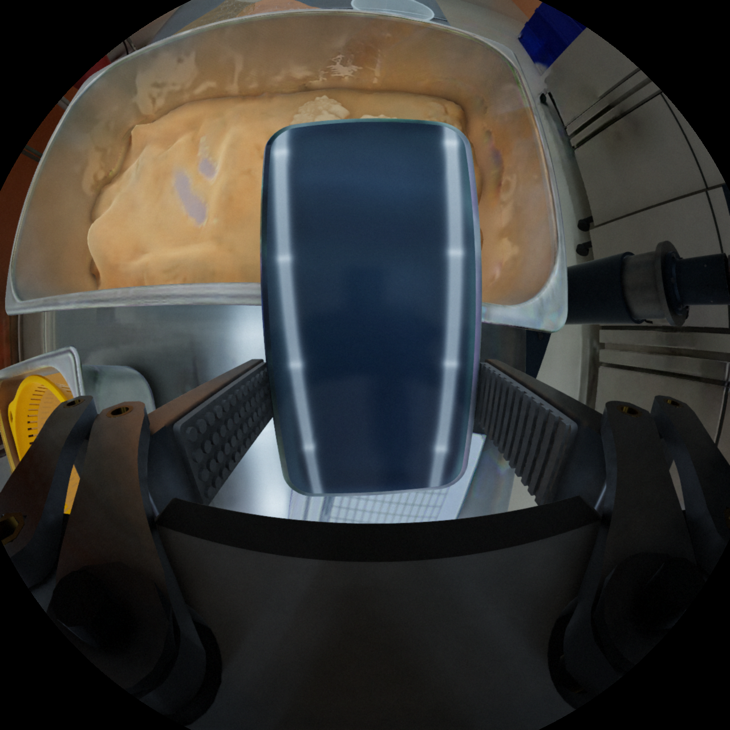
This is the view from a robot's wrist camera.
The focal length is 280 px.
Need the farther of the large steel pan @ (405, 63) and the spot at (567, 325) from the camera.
the spot at (567, 325)

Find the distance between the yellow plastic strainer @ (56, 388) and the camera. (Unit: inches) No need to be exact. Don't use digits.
six inches

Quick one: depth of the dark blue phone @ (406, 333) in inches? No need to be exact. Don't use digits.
three inches

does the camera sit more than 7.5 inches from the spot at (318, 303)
no

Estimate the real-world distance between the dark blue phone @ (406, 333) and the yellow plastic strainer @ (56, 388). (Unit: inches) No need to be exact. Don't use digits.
twelve inches

